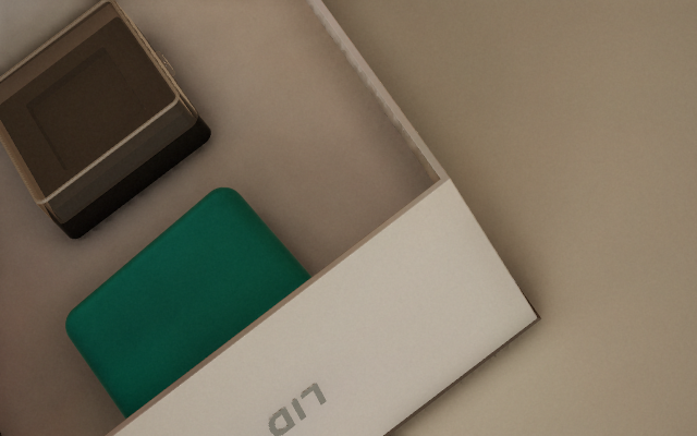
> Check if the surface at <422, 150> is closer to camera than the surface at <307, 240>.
yep
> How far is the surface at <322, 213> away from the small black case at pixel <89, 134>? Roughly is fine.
6 centimetres
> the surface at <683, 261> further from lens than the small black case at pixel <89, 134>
nope
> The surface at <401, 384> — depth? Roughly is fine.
34 centimetres
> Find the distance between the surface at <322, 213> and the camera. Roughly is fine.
39 centimetres
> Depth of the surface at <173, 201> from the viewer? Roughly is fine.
41 centimetres
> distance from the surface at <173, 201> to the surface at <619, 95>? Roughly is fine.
10 centimetres
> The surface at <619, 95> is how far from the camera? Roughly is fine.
37 centimetres
